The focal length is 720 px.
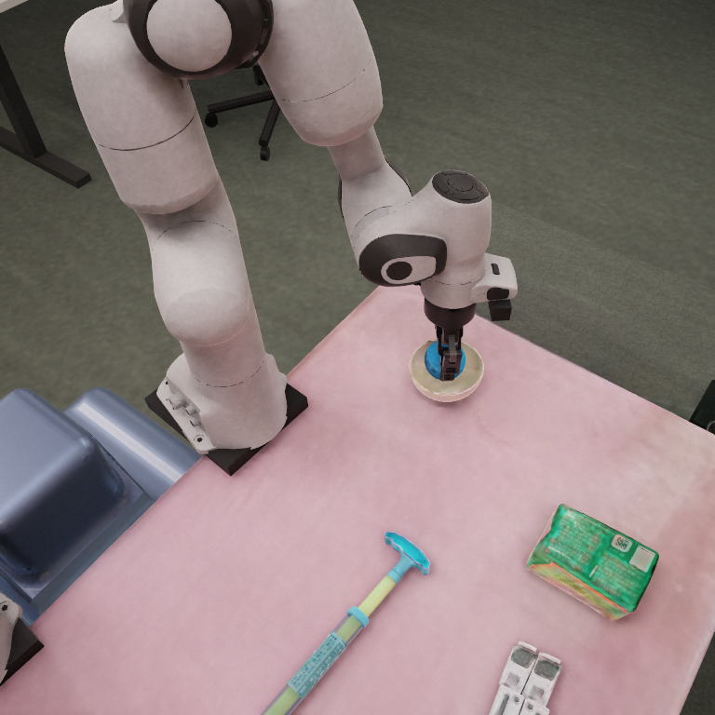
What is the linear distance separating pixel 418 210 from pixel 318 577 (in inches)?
20.04

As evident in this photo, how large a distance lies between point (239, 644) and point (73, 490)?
38.8 cm

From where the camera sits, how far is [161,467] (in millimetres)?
1527

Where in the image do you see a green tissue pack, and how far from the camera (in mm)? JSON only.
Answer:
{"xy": [573, 561], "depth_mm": 928}

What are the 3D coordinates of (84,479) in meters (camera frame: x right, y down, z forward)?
(-0.432, 0.194, 1.139)

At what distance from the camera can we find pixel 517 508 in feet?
3.408

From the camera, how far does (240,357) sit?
967mm

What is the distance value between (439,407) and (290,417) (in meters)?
0.240

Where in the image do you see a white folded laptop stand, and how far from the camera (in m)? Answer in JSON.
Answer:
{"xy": [545, 685], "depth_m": 0.874}

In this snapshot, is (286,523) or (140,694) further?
(286,523)

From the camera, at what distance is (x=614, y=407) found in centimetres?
114.4

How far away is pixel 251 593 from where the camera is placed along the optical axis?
0.978 meters

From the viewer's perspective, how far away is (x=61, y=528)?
1148 mm

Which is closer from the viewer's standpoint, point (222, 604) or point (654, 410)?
point (222, 604)

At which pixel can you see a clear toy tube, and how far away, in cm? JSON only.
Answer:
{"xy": [288, 696], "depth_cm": 86.1}

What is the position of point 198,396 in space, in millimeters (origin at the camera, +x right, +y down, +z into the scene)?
(-231, 56, 1047)

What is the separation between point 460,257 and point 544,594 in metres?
0.459

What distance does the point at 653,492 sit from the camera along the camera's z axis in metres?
1.045

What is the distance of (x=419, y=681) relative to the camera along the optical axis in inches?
35.19

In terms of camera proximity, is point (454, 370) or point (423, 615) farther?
point (454, 370)
